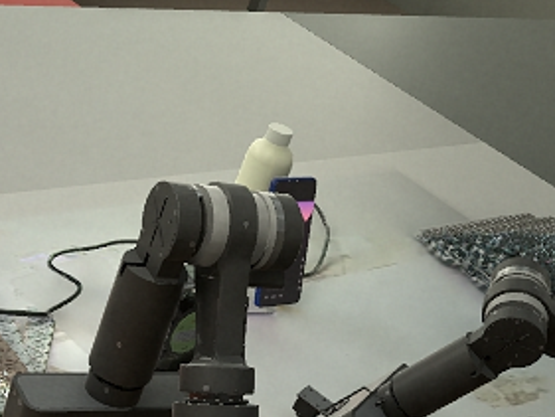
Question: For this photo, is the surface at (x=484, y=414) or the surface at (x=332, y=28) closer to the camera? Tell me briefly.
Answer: I'd say the surface at (x=484, y=414).

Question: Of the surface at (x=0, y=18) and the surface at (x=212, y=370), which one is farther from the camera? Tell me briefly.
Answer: The surface at (x=0, y=18), I'd say.

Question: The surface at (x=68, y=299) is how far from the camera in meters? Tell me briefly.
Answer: The depth is 1.51 m.

